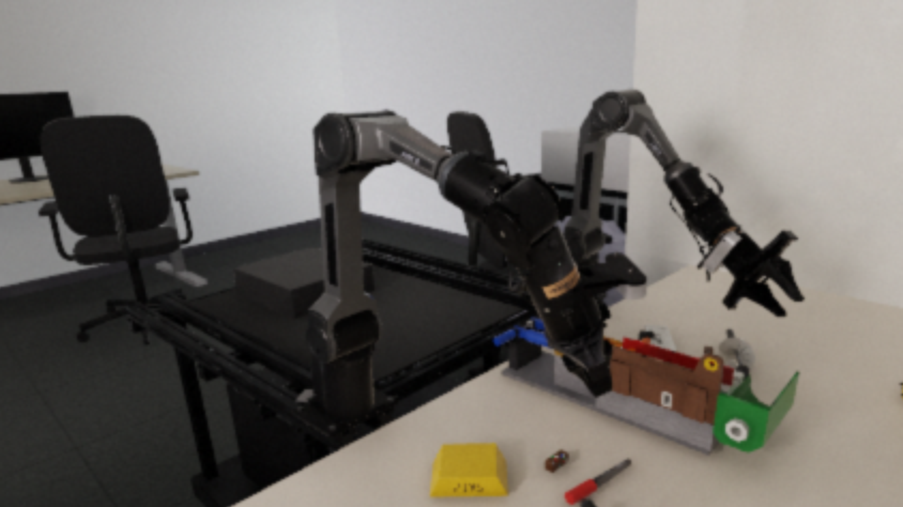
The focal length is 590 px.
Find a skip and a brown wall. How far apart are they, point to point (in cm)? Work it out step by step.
Skip: at (454, 461), depth ≈ 76.8 cm
Brown wall: at (643, 386), depth ≈ 84.7 cm
Difference in the image plane ≈ 27.9 cm
Depth difference = 84.7 - 76.8 = 7.9 cm
Straight-line distance = sqrt(difference in the image plane^2 + depth difference^2) = sqrt(27.9^2 + 7.9^2) = 29.0 cm
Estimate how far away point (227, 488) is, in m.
1.546
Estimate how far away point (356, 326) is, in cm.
83.7
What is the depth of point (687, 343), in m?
1.136
